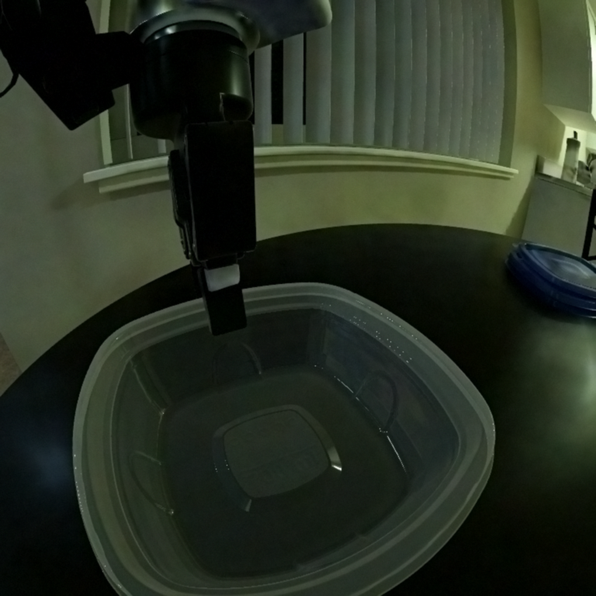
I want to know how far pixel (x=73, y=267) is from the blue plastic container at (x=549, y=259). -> 90.5cm
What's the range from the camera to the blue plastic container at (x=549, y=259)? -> 34.7cm
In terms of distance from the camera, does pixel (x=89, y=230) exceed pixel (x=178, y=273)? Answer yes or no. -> Yes
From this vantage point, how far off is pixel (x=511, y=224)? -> 146.0cm
